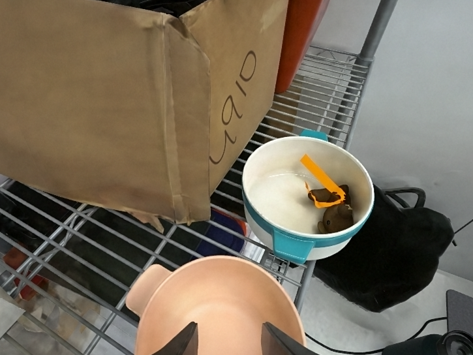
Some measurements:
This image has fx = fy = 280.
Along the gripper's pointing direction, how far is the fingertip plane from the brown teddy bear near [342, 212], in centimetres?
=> 16 centimetres
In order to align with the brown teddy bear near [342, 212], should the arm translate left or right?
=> right
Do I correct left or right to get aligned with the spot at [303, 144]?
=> right
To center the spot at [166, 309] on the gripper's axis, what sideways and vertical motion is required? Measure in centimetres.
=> 5 centimetres to the left, 10 centimetres down
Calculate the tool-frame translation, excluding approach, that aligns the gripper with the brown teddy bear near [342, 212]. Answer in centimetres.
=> 12 centimetres to the right, 5 centimetres down
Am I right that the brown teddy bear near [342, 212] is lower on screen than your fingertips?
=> no
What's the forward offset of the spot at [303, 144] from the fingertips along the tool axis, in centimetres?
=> 23 centimetres
